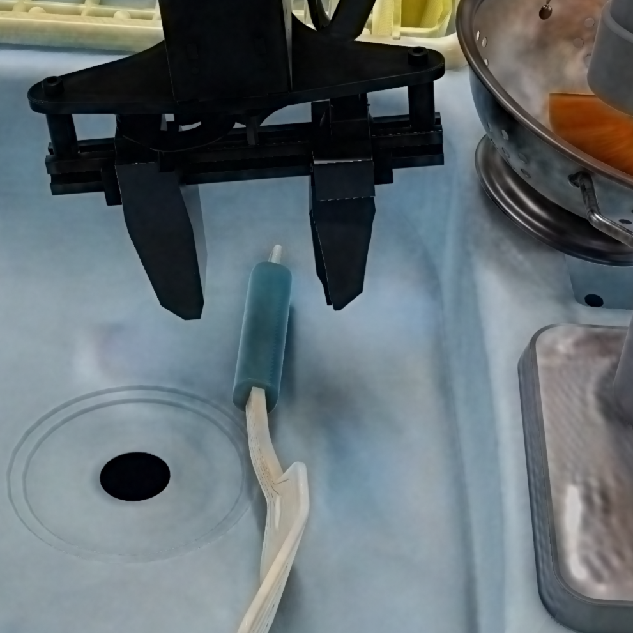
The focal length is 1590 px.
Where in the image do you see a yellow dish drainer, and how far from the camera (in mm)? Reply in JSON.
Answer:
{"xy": [68, 22], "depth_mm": 467}

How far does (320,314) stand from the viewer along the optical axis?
1.568 feet

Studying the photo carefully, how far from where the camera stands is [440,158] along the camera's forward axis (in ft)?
1.325

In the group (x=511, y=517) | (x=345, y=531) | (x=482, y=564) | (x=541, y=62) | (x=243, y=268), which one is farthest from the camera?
(x=243, y=268)

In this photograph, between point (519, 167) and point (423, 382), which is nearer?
point (519, 167)

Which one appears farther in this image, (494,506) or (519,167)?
(519,167)

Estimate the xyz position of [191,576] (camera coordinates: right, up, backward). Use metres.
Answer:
(-0.031, -0.066, -0.401)

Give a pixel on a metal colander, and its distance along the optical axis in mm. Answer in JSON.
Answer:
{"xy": [550, 205], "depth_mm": 414}

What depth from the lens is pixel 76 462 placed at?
43.2 centimetres

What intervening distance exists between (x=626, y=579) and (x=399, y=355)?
157 mm

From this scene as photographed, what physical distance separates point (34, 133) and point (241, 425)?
0.371ft

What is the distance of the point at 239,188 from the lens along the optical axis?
19.26 inches

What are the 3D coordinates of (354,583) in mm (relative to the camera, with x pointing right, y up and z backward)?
(10, -68, -402)

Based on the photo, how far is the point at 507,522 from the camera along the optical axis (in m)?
0.345

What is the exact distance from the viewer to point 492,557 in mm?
367

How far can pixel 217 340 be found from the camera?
1.534 feet

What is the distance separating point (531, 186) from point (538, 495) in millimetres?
106

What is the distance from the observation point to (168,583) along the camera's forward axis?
399 mm

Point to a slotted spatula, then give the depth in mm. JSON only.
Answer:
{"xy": [262, 398], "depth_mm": 423}

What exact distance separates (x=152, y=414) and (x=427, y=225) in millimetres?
103
